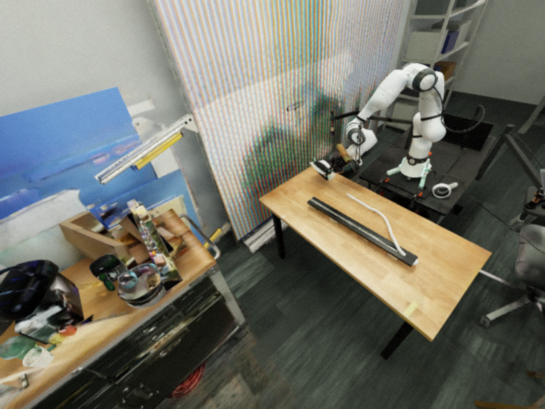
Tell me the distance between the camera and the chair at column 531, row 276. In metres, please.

The camera is 1.24 m from the chair at column 531, row 276.

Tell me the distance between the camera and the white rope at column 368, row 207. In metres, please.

The camera is 1.48 m from the white rope at column 368, row 207.

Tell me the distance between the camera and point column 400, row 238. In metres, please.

The camera is 1.31 m from point column 400, row 238.

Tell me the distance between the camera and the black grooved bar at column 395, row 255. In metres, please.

The camera is 1.18 m from the black grooved bar at column 395, row 255.

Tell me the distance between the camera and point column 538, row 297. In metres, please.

The camera is 1.50 m from point column 538, row 297.

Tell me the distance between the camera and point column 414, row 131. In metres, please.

The camera is 1.46 m from point column 414, row 131.

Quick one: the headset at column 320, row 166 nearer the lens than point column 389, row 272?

no

